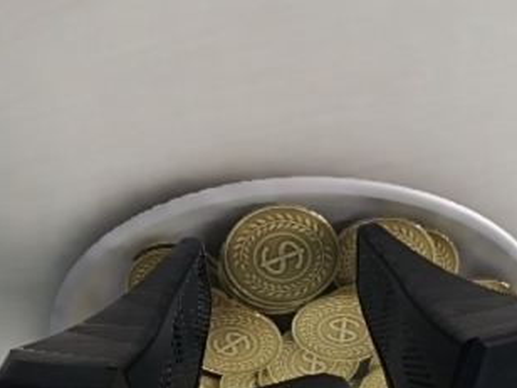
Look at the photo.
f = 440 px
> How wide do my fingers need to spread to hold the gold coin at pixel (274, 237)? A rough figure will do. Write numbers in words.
three centimetres
